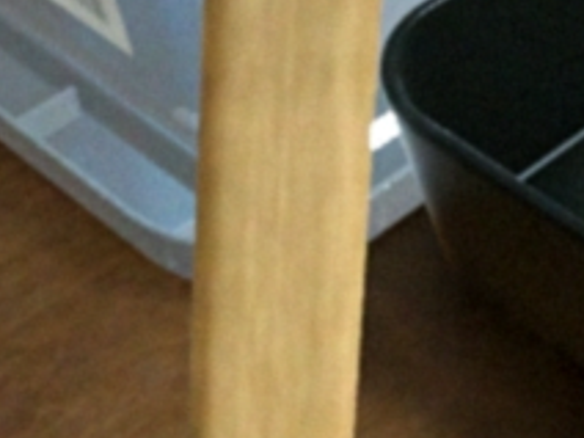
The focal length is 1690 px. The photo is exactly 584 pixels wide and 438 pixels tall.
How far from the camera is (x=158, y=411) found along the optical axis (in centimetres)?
27.8

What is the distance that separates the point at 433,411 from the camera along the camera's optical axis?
272 mm

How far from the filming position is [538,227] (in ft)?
0.807

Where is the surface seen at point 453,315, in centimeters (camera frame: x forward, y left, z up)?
(28.7, -2.7, -1.6)

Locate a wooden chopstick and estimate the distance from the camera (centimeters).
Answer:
(307,48), 6.5 centimeters

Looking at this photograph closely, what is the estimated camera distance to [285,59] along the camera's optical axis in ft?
0.214

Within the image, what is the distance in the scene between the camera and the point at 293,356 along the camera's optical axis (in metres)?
0.068

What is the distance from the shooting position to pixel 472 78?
289 mm

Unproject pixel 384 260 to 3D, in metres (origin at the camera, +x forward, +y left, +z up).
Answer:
(0.298, -0.016, -0.007)

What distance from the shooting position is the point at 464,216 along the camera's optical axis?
266 mm

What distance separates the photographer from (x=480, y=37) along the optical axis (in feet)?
0.941
